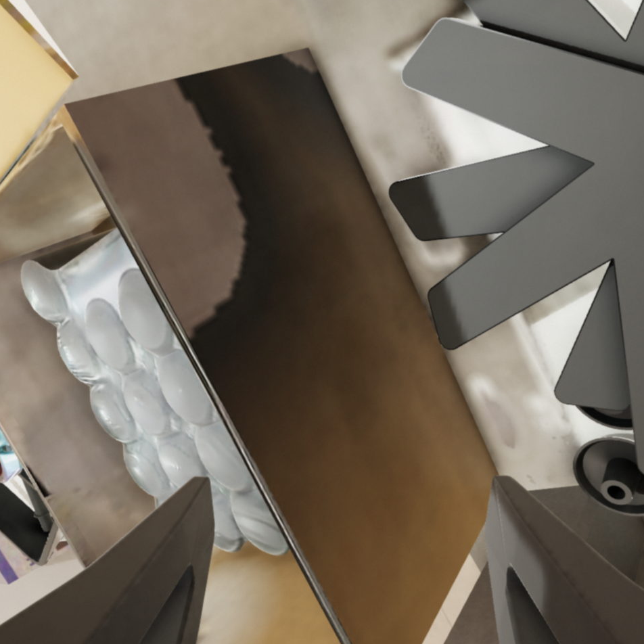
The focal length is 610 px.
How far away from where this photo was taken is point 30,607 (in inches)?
2.73

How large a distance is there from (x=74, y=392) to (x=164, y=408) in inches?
5.23

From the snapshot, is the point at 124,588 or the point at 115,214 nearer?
the point at 124,588

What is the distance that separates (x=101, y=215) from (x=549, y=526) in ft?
1.38

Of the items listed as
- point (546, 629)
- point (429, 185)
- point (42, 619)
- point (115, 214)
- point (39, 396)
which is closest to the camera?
point (42, 619)

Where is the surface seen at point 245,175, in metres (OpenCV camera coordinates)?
(-0.032, -0.063, 0.258)

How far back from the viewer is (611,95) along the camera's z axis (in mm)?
210

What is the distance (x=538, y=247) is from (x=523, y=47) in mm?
77

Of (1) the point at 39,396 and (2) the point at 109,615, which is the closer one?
(2) the point at 109,615

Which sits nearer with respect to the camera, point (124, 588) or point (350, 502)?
point (124, 588)

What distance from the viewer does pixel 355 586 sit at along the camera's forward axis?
25.7 centimetres

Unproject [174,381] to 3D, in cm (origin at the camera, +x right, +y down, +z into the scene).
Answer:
(-8.0, 3.2, 33.1)

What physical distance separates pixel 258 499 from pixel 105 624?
276mm

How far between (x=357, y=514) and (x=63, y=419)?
0.867 ft

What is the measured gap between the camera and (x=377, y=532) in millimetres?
272

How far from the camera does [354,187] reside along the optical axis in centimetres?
30.8

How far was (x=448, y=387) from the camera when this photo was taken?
0.33 metres

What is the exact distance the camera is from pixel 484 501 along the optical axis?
13.16 inches

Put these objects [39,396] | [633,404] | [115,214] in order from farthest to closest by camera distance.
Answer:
[39,396] → [633,404] → [115,214]

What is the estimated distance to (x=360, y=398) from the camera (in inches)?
11.04

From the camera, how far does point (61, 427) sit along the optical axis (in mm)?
436

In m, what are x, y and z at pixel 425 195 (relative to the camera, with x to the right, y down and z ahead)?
(0.048, -0.059, 0.278)

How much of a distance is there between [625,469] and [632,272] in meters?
0.11
